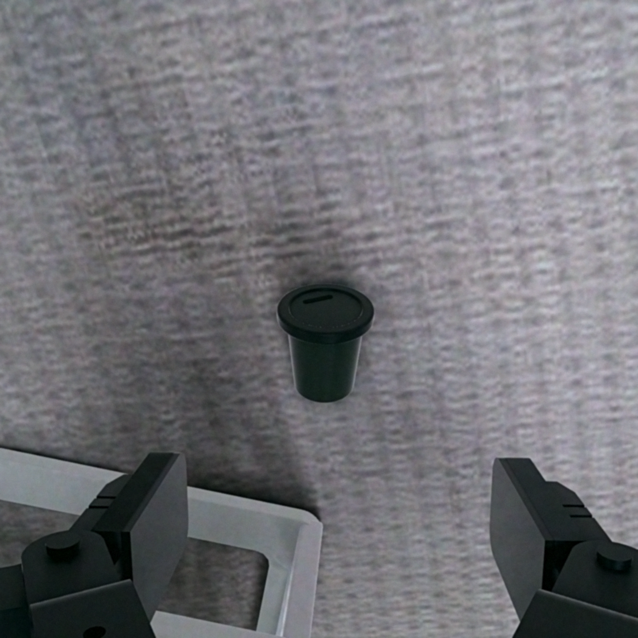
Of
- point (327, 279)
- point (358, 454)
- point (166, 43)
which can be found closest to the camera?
point (166, 43)

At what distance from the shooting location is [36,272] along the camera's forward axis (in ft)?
0.762

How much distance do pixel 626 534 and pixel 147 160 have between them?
0.700 ft

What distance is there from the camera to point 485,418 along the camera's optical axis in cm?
23.8

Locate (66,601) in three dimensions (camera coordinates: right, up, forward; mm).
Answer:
(-31, -34, 83)

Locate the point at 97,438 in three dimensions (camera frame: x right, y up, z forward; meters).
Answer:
(-0.083, -0.045, 0.255)

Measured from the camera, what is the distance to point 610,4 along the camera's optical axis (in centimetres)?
18.8

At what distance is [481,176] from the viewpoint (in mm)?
207

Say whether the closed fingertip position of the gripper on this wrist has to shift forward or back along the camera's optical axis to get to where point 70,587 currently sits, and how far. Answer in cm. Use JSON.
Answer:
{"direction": "back", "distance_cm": 5.4}

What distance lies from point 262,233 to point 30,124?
8.0 centimetres

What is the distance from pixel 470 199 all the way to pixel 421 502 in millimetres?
113

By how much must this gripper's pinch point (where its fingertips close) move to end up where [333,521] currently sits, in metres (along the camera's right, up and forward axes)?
(0.001, -0.038, 0.110)

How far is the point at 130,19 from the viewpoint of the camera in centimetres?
20.0

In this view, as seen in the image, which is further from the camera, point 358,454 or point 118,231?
point 358,454

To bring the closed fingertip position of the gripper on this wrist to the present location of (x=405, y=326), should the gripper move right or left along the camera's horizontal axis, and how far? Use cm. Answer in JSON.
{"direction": "right", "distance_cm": 2.5}

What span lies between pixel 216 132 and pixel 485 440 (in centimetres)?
13.9

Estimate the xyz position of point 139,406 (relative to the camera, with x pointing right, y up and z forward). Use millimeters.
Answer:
(-65, -32, 248)

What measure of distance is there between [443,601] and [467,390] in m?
0.092

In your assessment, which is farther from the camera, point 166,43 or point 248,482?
point 248,482

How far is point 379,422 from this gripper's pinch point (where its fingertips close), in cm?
9.5

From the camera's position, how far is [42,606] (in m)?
0.082

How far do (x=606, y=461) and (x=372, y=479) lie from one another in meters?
0.083

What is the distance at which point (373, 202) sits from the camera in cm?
21.3

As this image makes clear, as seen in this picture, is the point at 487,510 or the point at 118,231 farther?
the point at 487,510

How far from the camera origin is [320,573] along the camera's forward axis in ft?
0.878

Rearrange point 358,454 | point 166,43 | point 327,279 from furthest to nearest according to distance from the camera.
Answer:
point 358,454
point 327,279
point 166,43

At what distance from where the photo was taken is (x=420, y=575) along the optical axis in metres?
0.264
